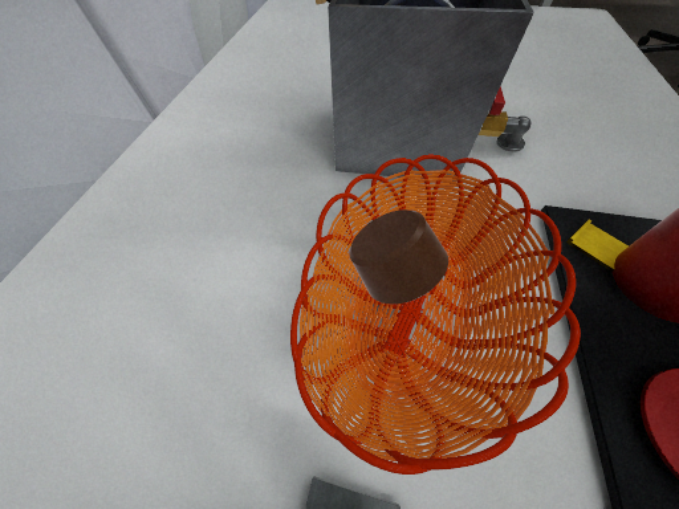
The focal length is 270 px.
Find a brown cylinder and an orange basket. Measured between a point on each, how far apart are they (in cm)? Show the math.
Brown cylinder: at (398, 244), depth ≈ 14.2 cm
Orange basket: at (386, 408), depth ≈ 14.0 cm
Difference in the image plane ≈ 8.6 cm
Depth difference = 14.2 − 14.0 = 0.2 cm
Straight-line distance = √(difference in the image plane² + depth difference²) = √(8.6² + 0.2²) = 8.6 cm
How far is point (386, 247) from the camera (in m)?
0.146
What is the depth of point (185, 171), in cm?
26.4
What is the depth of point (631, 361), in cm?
15.7
